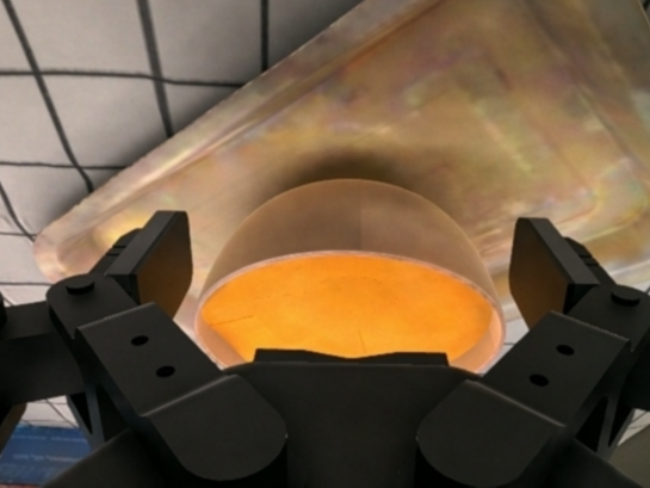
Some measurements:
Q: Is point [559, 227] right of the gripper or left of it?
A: Right.
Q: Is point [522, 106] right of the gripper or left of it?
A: Right.
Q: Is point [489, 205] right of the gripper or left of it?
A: Right.
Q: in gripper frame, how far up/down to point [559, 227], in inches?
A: Down: 1.4 inches.
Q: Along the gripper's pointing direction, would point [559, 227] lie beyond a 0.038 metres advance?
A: Yes.
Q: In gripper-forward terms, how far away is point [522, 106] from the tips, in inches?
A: 2.1 inches.
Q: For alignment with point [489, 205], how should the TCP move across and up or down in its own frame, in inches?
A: Right: 2.3 inches, down: 0.9 inches.
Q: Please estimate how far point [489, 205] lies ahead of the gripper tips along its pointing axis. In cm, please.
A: 8.2 centimetres.
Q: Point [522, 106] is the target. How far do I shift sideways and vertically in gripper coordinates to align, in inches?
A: Right: 2.3 inches, up: 1.0 inches.
